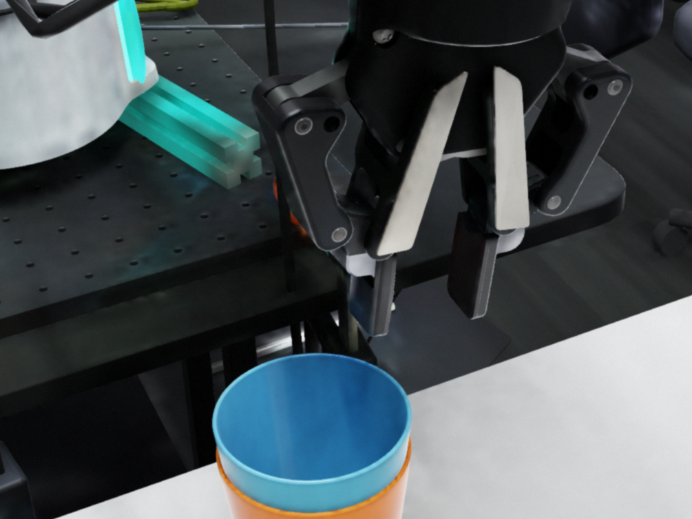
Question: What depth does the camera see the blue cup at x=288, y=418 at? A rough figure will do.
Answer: roughly 60 centimetres

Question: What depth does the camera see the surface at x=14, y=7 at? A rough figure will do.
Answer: roughly 49 centimetres

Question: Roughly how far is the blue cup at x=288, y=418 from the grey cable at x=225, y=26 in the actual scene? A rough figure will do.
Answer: roughly 46 centimetres

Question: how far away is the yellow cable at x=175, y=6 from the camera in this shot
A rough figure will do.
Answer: roughly 103 centimetres

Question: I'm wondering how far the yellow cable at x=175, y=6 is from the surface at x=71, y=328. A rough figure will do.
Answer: roughly 35 centimetres

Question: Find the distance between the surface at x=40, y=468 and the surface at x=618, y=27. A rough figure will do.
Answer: roughly 104 centimetres

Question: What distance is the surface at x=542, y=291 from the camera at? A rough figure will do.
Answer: roughly 244 centimetres

